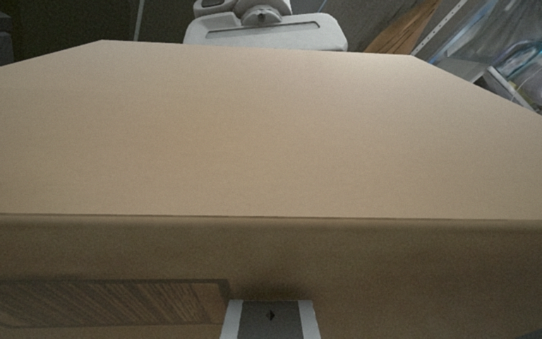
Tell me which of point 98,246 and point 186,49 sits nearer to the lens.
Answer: Point 98,246
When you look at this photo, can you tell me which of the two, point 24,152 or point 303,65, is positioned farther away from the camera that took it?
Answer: Point 303,65
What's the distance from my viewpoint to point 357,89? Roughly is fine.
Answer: 13 centimeters
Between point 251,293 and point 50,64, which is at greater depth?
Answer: Point 50,64
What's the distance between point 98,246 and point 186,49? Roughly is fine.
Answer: 18 centimeters
